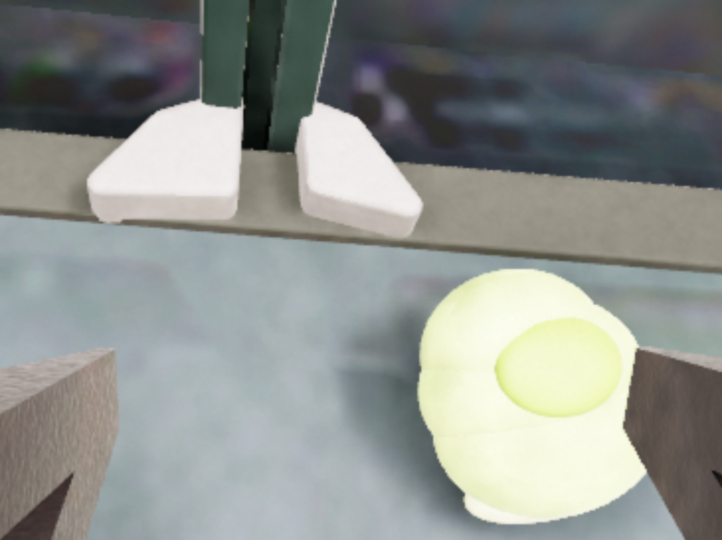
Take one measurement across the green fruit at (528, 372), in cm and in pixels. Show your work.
Actual span ≈ 4.7 cm
Opposite edges: (522, 269), (538, 521)
Apparent span = sqrt((538 - 522)^2 + (521 - 269)^2) = 253 px
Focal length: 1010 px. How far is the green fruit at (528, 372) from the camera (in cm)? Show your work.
Distance = focal length * actual span / apparent span = 1010 * 4.7 / 253 = 18.8 cm
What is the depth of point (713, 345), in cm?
22.4
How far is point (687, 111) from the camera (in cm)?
29.3
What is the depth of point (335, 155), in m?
0.220
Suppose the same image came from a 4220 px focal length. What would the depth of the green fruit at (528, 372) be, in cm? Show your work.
Distance = focal length * actual span / apparent span = 4220 * 4.7 / 253 = 78.4 cm
